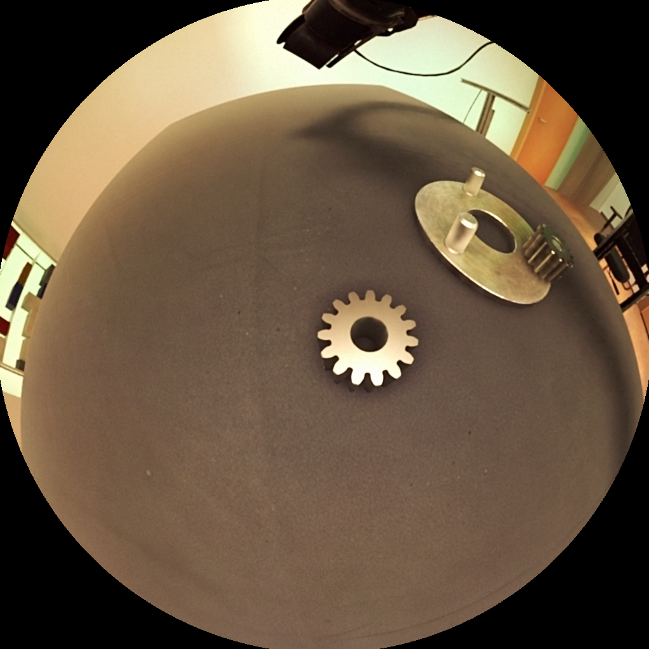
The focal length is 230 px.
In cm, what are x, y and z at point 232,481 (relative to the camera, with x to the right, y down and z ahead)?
(-4.6, 7.9, 8.8)

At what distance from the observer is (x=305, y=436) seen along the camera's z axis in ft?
0.321

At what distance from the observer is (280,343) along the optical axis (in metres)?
0.117

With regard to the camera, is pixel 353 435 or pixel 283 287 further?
pixel 283 287

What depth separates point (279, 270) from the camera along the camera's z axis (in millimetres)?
136

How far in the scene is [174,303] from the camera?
0.433 feet

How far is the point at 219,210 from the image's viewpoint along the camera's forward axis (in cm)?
17.0

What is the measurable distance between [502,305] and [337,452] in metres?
0.137

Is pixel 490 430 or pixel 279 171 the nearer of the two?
pixel 490 430

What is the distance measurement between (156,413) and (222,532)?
0.078 meters

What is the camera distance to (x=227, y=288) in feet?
0.438

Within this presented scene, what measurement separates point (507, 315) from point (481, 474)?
100 mm

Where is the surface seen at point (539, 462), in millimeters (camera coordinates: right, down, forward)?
(134, 86, 76)

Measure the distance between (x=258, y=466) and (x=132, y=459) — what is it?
0.303 feet

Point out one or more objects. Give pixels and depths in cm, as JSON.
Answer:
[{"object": "silver gear", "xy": [367, 316], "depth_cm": 9.3}, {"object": "silver carrier plate", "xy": [504, 272], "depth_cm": 12.0}]

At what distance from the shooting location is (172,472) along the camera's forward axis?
0.291 feet

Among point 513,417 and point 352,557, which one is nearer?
point 352,557

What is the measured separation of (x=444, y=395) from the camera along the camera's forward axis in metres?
0.101
